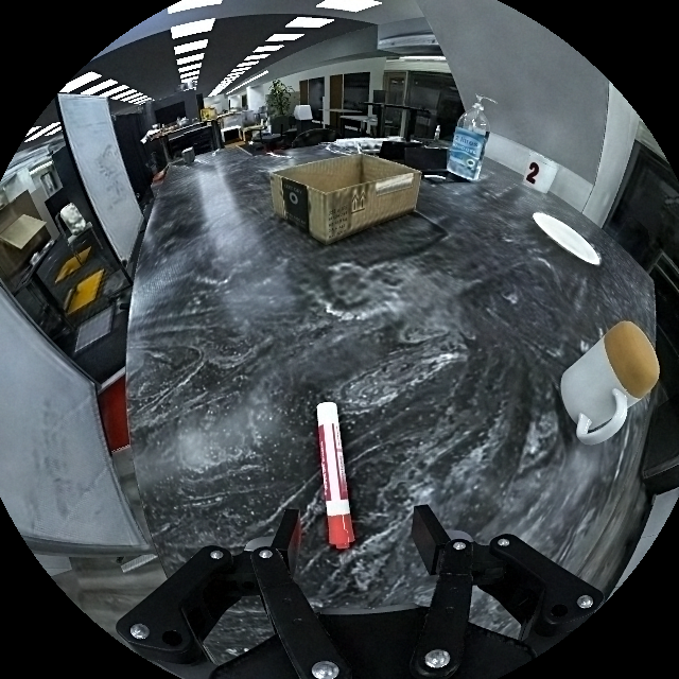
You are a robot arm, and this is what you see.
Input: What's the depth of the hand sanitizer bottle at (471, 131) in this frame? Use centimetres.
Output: approximately 52.9 centimetres
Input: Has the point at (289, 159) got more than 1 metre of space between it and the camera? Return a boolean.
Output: false
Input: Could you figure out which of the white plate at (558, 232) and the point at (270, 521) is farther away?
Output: the white plate at (558, 232)
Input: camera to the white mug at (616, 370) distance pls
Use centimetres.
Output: approximately 14.3 centimetres
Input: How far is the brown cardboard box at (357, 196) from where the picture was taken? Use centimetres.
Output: approximately 34.2 centimetres
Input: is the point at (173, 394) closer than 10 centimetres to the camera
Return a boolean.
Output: false
